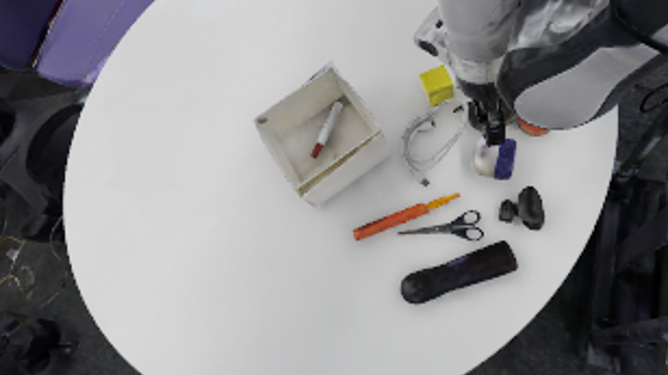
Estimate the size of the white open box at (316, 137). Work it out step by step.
True size ≈ 19.7 cm
Opposite edges: (277, 166), (365, 104)
Size in pixels = √((365 − 277)² + (166 − 104)²) = 108 px
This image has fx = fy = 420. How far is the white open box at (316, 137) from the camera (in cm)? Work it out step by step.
Depth = focal length × true size ÷ size in pixels = 420 × 19.7 ÷ 108 = 76.6 cm
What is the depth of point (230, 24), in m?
1.051
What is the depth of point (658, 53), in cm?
29.0
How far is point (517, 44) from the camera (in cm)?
37.1
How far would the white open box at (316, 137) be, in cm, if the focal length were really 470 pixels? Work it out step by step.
Depth = focal length × true size ÷ size in pixels = 470 × 19.7 ÷ 108 = 85.7 cm
